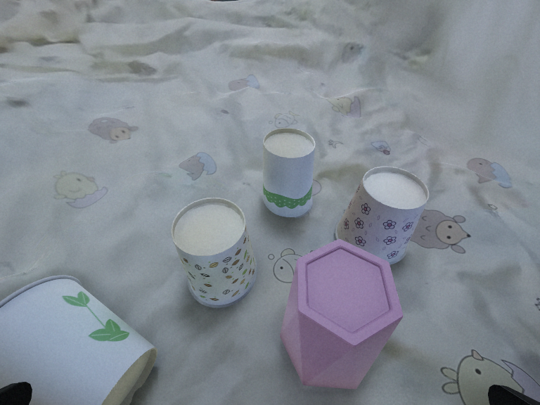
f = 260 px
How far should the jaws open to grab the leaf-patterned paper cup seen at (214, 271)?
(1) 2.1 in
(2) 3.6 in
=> (1) 2.1 in
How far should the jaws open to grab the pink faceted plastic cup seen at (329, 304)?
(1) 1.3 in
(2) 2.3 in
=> (2) 2.3 in
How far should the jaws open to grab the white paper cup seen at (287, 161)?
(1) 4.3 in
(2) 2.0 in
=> (2) 2.0 in
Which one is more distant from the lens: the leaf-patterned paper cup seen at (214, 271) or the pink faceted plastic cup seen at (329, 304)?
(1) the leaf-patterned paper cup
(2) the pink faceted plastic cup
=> (1) the leaf-patterned paper cup
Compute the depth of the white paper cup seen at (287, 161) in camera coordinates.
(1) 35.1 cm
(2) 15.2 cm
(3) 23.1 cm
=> (3) 23.1 cm
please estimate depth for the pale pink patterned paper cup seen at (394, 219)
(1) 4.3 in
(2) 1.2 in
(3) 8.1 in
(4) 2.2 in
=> (3) 8.1 in
